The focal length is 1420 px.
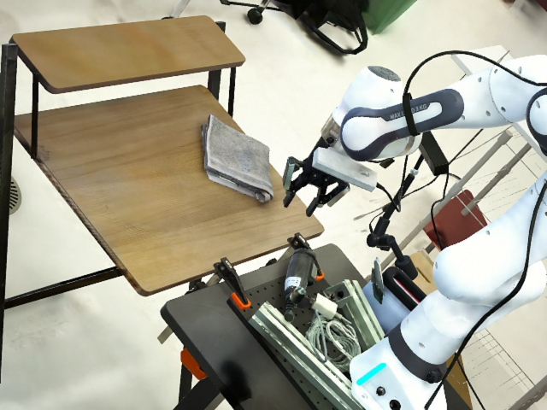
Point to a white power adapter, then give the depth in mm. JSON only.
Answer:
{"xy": [322, 308], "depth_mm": 2839}

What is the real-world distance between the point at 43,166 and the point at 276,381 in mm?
602

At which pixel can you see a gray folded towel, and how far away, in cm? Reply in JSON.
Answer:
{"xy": [242, 162], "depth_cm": 306.3}

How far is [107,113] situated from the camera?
293.5 cm

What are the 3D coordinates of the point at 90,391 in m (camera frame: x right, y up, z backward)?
(-0.439, -0.447, -3.399)

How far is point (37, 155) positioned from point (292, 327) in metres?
0.59

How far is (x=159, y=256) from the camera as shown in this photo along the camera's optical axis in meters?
2.71

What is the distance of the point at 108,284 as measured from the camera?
370.7cm

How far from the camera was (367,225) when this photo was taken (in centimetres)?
467.4

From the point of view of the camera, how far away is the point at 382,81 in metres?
2.68

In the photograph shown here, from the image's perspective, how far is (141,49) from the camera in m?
2.93

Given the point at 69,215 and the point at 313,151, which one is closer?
the point at 313,151

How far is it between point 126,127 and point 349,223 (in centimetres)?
177.9

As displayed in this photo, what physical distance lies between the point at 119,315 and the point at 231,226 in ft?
2.73

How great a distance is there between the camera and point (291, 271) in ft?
9.26

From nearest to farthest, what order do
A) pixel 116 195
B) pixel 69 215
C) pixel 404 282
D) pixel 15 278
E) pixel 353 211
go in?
pixel 116 195, pixel 404 282, pixel 15 278, pixel 69 215, pixel 353 211

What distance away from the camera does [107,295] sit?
3673 mm

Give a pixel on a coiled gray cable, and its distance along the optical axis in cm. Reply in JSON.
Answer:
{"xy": [351, 343], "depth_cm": 282.8}

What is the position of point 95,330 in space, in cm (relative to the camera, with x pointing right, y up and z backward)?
(-44.6, -31.6, -355.5)

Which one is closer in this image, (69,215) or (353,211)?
(69,215)
